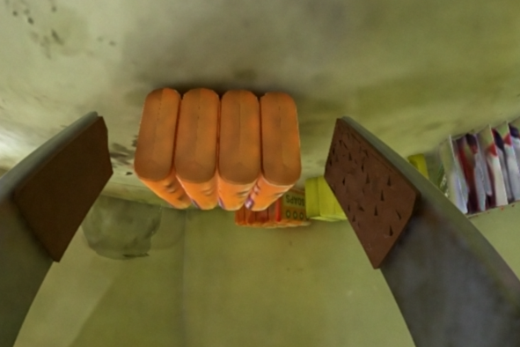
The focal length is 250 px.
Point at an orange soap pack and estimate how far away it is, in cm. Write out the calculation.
Pixel: (266, 143)
Edge pixels: (136, 146), (300, 152)
Size in the image = √((300 − 136)² + (152 − 146)²) = 164 px
Actual size ≈ 6.2 cm
Depth = focal length × actual size / size in the image = 250 × 6.2 / 164 = 9.5 cm
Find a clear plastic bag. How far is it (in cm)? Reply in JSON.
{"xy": [109, 218], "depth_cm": 31.1}
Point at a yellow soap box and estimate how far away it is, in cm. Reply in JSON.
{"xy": [316, 213], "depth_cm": 21.2}
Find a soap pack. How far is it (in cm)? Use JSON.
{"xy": [511, 131], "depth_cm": 9.3}
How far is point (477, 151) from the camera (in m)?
0.113
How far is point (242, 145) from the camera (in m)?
0.090
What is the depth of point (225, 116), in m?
0.093
